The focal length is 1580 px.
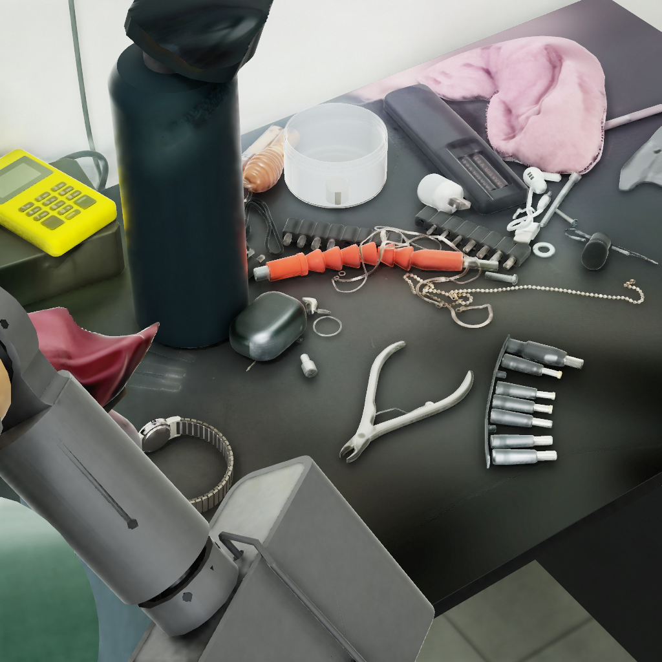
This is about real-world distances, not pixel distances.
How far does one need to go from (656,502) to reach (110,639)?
966 millimetres

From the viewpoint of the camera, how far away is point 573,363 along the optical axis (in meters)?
1.081

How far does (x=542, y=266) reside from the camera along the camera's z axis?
116.9cm

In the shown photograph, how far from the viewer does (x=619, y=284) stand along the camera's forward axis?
1154mm

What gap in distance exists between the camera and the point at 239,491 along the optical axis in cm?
63.6

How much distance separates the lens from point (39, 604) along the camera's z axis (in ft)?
0.628

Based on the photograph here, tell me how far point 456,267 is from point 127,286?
241 millimetres

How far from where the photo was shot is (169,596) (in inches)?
22.26

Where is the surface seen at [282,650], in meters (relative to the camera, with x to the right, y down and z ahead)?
(-0.018, 0.116, 0.574)

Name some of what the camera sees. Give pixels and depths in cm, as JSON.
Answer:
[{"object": "pink cloth", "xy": [564, 94], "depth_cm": 124.7}, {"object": "yellow handheld keypad", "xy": [69, 211], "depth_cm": 112.8}, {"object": "translucent plastic container", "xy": [338, 175], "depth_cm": 119.5}]

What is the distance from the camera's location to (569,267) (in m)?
1.168

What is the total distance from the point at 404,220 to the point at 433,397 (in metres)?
0.191

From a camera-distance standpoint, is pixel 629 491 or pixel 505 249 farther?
pixel 505 249

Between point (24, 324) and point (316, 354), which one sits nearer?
point (24, 324)

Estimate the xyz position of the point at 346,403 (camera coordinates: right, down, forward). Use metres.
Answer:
(0.011, 0.049, 1.065)

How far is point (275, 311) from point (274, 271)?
0.197 feet

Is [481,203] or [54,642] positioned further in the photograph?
[481,203]

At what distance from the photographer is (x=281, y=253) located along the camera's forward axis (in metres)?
1.178
